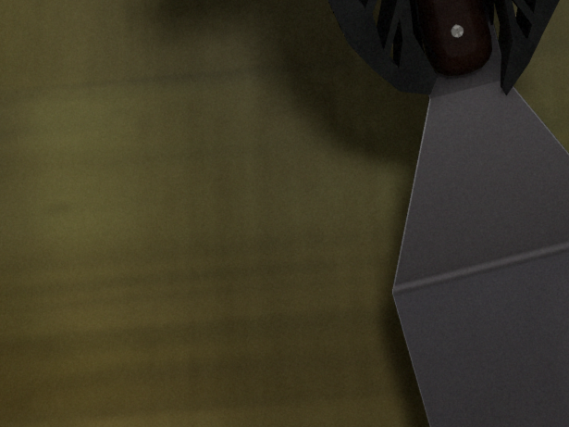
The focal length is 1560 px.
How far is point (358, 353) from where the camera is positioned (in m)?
0.514

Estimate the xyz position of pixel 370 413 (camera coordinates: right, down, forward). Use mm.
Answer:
(28, 65, 504)

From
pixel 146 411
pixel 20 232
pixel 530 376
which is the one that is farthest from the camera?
pixel 20 232

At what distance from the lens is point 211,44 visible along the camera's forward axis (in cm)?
57.4

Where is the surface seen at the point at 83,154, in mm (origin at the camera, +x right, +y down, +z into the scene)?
(-72, -21, 560)

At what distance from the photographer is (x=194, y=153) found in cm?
55.5

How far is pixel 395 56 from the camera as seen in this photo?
0.471 m

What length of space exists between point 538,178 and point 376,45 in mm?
66

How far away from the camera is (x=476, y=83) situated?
1.571 feet

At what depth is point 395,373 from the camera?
1.671ft

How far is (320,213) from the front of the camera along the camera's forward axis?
0.538 meters

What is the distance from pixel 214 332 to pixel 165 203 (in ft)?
0.174

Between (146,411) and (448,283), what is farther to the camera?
(146,411)

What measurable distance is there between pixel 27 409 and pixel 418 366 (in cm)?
13.8

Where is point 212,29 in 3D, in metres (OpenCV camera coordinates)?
(-0.027, -0.068, 0.577)

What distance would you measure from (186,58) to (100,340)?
112 millimetres

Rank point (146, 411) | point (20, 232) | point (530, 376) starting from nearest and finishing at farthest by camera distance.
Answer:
point (530, 376) < point (146, 411) < point (20, 232)

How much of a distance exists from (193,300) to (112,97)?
3.45 inches

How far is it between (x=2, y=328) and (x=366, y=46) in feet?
0.546

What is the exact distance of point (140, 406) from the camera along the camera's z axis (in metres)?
0.515

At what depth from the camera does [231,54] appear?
57.1 cm

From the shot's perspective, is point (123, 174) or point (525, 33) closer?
point (525, 33)

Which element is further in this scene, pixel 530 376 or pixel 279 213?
pixel 279 213
